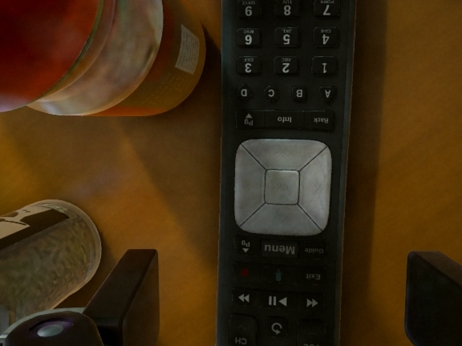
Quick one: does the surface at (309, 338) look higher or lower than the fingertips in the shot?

lower

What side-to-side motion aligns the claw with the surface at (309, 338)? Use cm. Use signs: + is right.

1.8

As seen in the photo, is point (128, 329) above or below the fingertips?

below

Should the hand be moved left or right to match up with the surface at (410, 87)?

right

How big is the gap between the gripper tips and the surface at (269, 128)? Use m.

0.063

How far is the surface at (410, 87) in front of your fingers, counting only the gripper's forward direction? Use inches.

2.7

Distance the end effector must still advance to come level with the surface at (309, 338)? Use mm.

48

